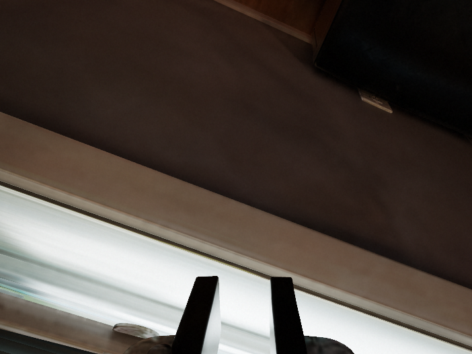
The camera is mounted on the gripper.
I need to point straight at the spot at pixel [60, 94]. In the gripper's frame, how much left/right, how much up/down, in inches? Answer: Left 7.9 in; up 2.8 in
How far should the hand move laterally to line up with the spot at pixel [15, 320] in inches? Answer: Left 6.0 in
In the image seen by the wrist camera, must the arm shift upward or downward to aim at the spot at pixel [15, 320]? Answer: Down
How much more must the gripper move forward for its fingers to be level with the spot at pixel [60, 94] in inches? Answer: Roughly 10.6 in
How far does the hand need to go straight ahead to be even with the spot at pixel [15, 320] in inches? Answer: Roughly 3.6 in
